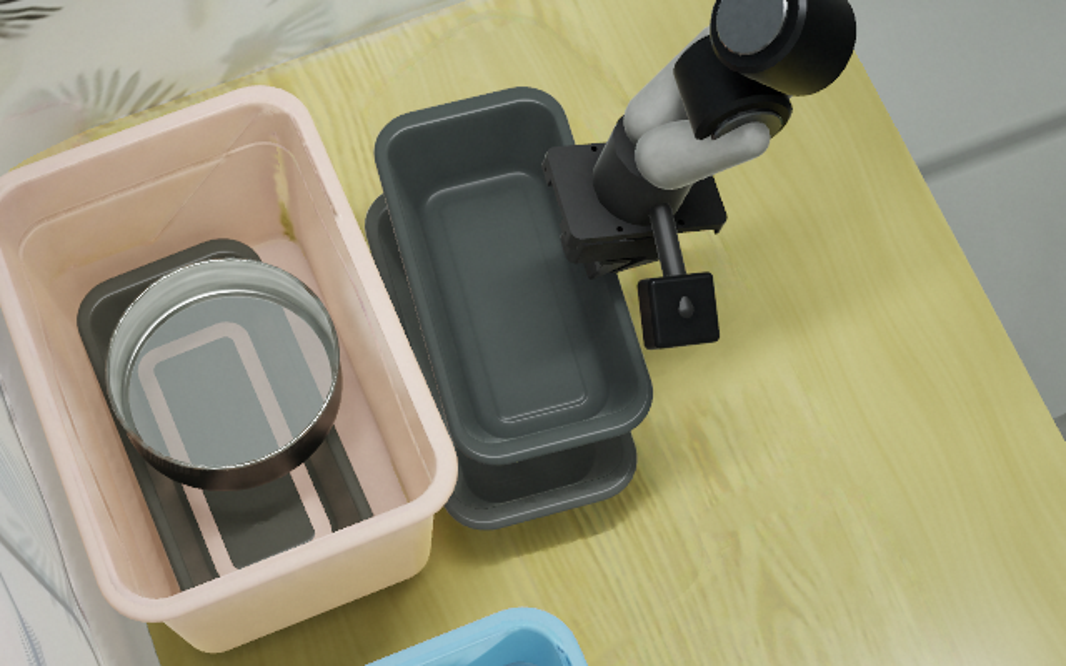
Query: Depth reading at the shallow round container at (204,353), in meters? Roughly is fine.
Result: About 1.5 meters.
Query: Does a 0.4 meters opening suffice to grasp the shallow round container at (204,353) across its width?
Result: Yes.
